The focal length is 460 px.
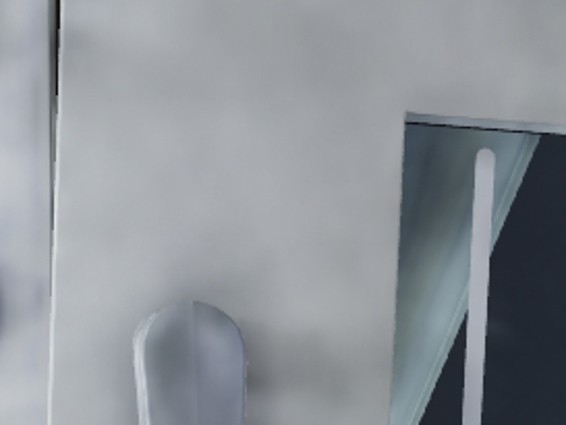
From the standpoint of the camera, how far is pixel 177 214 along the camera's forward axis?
102 mm

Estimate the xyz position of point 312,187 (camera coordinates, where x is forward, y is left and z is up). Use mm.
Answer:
(116, -4, 5)

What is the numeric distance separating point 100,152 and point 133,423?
6.0 centimetres

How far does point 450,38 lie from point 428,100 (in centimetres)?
1.6

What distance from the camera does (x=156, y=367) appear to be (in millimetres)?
71

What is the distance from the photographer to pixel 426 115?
0.429 ft

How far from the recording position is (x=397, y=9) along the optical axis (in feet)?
0.43

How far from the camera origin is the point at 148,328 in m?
0.07

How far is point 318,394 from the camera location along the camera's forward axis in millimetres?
110

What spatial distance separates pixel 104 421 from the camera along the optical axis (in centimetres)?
8.9

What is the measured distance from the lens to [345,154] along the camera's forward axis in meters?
0.12

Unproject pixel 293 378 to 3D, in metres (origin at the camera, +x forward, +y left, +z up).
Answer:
(0.108, -0.001, -0.039)

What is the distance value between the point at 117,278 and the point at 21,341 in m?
0.06

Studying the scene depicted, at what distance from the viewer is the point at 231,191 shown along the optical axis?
0.353ft

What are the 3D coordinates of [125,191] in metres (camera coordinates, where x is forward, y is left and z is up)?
(0.098, 0.035, 0.005)
